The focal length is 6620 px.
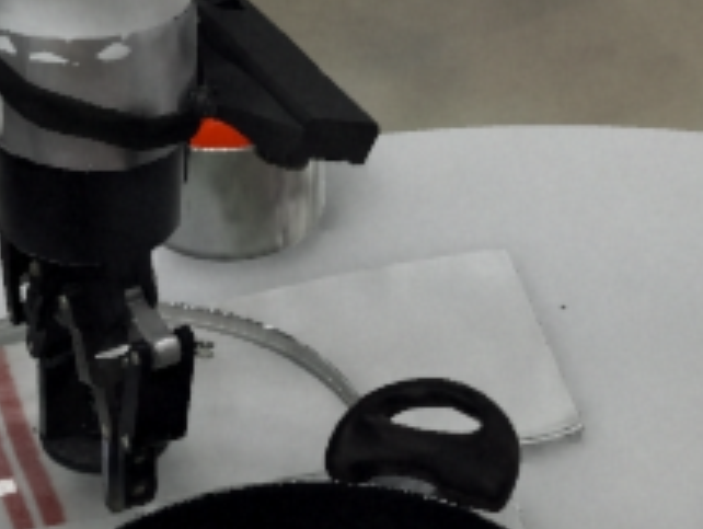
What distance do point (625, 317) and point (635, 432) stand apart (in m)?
0.088

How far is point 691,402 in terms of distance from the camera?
3.017 m

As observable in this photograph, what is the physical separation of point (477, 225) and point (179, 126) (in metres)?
0.577

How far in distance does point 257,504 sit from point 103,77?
315 mm

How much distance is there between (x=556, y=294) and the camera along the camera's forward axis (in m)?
3.090

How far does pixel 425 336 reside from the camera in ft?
10.016

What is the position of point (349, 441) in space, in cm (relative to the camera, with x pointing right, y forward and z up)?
(-0.1, 282.7, -7.6)

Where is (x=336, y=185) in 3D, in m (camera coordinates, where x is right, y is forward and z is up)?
(-0.007, 3.169, 0.038)

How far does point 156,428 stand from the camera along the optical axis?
262.7cm

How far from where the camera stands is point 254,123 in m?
2.599

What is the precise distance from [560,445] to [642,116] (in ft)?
4.841

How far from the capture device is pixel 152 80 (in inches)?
100.82

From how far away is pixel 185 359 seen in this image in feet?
8.555

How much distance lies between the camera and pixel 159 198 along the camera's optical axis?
8.541 feet

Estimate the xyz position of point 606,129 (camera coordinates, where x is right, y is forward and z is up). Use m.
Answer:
(0.123, 3.198, 0.065)

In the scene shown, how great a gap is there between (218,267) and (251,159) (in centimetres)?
6.2

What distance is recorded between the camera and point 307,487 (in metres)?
2.803
